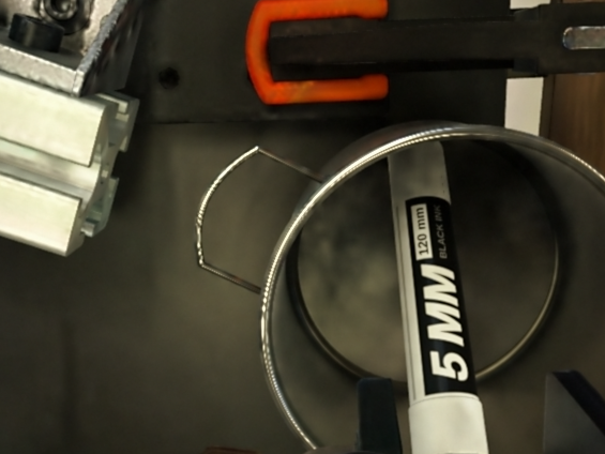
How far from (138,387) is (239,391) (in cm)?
3.4

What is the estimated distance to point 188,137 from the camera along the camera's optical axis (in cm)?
23.8

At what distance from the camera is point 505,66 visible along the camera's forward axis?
8.37 inches

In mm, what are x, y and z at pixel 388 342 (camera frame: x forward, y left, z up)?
(248, -28, -38)

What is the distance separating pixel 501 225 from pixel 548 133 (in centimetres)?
5.0

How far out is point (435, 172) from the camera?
0.21 meters

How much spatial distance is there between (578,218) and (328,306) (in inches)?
3.19

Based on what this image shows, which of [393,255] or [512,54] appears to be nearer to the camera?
[512,54]

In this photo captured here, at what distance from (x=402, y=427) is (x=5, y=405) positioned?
13.4 cm

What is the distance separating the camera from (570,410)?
146 mm

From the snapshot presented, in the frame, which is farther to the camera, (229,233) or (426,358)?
(229,233)

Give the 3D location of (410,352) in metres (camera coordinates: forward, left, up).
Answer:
(0.193, -0.028, -0.032)

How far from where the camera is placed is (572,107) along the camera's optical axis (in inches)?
10.47

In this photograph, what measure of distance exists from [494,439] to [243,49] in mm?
131

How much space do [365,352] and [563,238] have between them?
7.2cm

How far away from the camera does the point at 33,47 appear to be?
0.646 ft

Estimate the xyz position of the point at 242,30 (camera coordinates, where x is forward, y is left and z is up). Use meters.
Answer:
(0.219, 0.017, 0.055)

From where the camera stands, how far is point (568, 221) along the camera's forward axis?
0.23 m

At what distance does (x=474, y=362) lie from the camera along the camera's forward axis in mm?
248

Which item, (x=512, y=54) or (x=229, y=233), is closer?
(x=512, y=54)

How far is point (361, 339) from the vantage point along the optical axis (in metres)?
0.25
